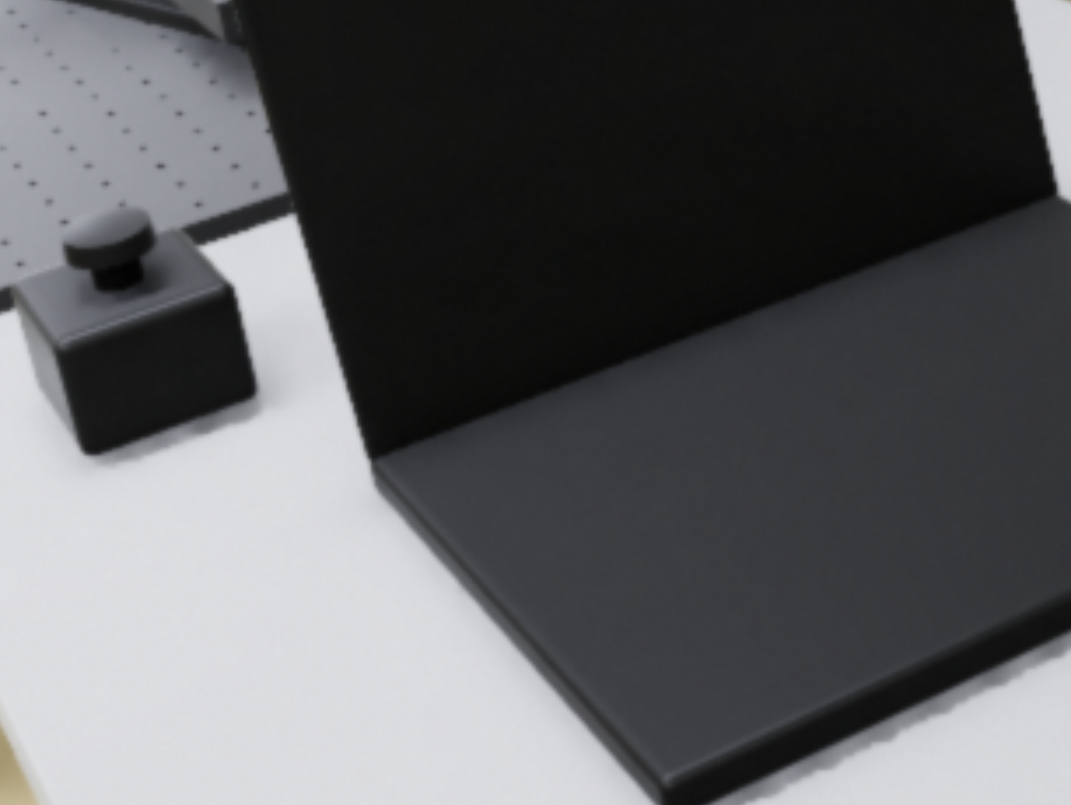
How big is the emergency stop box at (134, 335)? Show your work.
Physical size ~ 9.8 cm
Edges: (90, 214), (170, 430)
Apparent size = sqrt((170 - 90)**2 + (430 - 214)**2) = 230 px
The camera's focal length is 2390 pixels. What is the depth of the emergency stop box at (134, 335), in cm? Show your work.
Depth = focal length * physical size / apparent size = 2390 * 9.8 / 230 = 101.8 cm
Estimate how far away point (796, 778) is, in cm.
76.6
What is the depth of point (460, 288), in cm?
95.7
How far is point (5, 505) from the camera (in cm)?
98.5
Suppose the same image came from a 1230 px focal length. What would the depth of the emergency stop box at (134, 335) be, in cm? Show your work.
Depth = focal length * physical size / apparent size = 1230 * 9.8 / 230 = 52.4 cm
